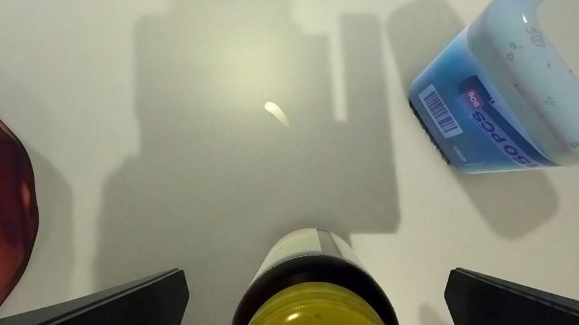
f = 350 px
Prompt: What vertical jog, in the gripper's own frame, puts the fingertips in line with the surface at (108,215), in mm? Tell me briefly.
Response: You'd move 45 mm down.

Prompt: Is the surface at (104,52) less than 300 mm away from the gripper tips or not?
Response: yes

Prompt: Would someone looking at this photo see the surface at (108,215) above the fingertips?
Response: Yes.

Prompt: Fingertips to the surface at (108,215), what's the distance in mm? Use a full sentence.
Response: The separation between the fingertips and the surface at (108,215) measures 139 mm.

